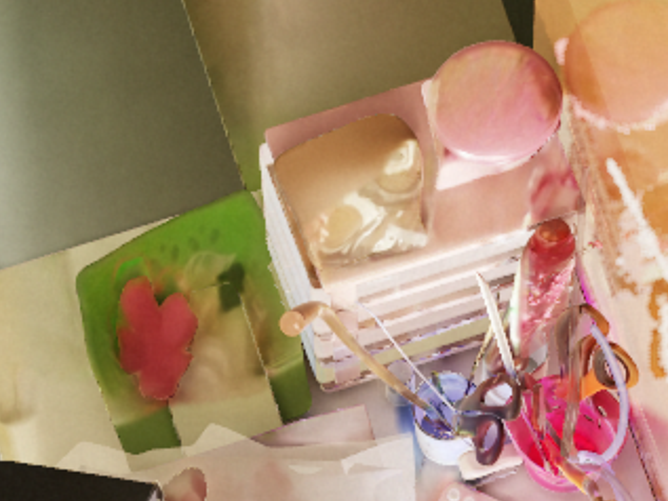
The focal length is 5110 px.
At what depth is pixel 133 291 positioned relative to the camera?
473.5 cm

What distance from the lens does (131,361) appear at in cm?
471.8

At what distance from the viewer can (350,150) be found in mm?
4495

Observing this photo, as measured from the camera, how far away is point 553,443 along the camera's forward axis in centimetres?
475.7

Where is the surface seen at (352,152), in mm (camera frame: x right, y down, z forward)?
(17, -86, 4494)

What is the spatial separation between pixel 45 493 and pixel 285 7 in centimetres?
67.6

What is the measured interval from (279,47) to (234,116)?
0.082 meters

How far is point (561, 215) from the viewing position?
4523 millimetres

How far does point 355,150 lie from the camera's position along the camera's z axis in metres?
4.494

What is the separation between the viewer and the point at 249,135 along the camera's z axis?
4.864 meters

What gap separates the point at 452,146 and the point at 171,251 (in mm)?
385

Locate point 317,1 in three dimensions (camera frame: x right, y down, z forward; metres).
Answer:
(-0.016, -0.240, 4.906)

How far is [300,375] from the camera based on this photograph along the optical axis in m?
4.751

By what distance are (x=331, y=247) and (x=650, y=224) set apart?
36.9cm
